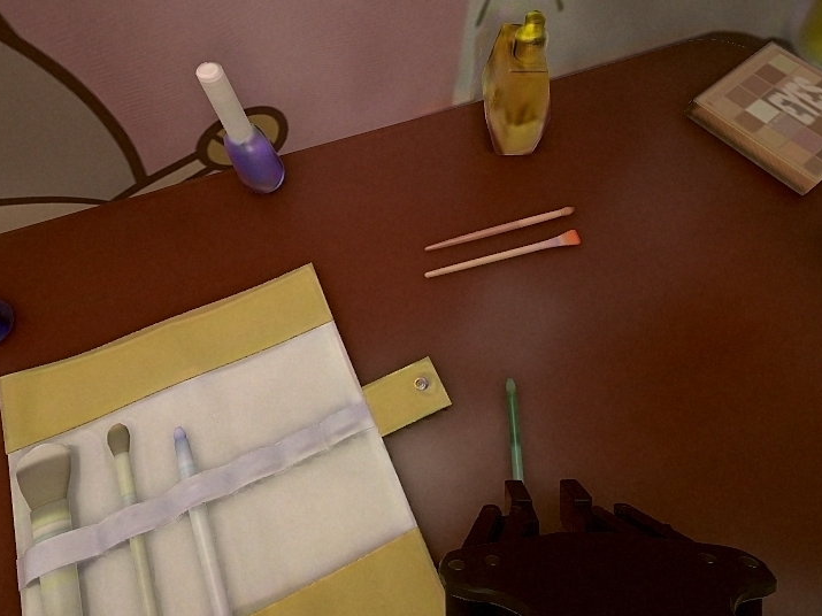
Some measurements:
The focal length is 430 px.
I need to line up with the spot at (x=409, y=603). How far sideways? Give it in cm.
5.8cm to the left.
How far must I push the gripper forward so the fingertips line up with the gold perfume bottle at pixel (x=512, y=94)? Give it in cm.
9.7cm.
If the end effector travels 28cm straight along where it's pointed, does it stop short of the eyeshadow palette? Yes or no?
No.
Does reaching the spot at (x=274, y=153) mean moving the hand left or right?
Left.
